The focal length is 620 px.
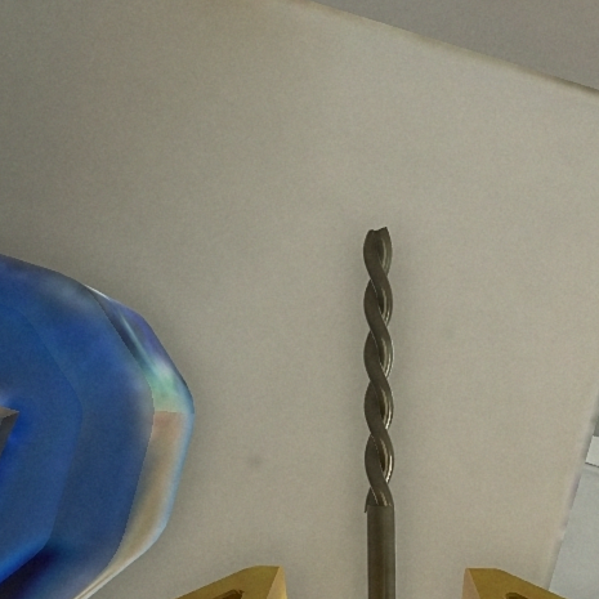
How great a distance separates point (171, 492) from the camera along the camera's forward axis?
4.31 inches

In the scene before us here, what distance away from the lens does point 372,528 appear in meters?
0.102

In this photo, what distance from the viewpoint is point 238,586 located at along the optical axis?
0.084 m

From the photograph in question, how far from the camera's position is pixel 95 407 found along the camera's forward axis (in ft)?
0.291

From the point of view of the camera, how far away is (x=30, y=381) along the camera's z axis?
0.088 m

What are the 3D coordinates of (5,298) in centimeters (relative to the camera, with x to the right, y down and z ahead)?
(-4.0, 0.1, 9.2)

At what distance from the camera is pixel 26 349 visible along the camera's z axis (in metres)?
0.089

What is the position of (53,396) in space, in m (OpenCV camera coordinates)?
(-0.033, 0.014, 0.088)

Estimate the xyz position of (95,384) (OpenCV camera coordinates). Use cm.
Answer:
(-2.8, 1.2, 9.0)

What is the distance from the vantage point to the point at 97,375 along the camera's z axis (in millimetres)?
91

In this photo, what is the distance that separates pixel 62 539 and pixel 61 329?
0.029m

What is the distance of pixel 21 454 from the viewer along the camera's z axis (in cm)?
8.7

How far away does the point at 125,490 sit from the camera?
0.091 m
